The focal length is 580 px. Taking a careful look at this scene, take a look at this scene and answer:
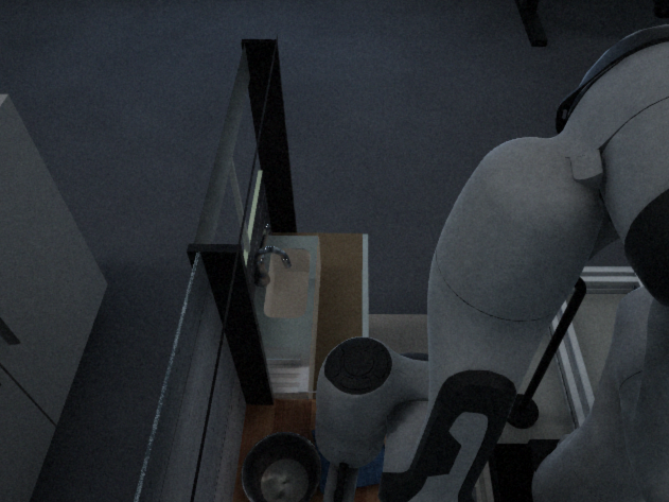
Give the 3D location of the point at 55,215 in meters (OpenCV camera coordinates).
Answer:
(-0.673, -0.085, 1.432)

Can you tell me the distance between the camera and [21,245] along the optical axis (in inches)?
50.84

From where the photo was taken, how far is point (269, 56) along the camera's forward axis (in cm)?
98.1

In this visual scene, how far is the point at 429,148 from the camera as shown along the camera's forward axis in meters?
2.18

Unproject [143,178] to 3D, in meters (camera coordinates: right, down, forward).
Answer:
(-0.678, -0.257, 2.093)

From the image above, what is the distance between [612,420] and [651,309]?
0.21 meters

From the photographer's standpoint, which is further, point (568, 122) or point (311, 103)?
point (311, 103)

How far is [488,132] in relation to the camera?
2235 mm

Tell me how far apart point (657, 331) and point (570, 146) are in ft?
0.71

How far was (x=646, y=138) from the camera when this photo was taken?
0.33 meters

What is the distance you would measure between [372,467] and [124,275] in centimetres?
118.9

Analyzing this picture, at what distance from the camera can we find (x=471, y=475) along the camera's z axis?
518 mm

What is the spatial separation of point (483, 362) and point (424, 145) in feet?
5.97

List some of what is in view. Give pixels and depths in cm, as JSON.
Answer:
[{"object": "metal bowl", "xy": [284, 460], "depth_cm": 90.0}]

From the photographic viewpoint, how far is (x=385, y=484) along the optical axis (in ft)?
1.90

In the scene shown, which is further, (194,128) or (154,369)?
(194,128)

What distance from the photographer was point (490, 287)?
1.335ft
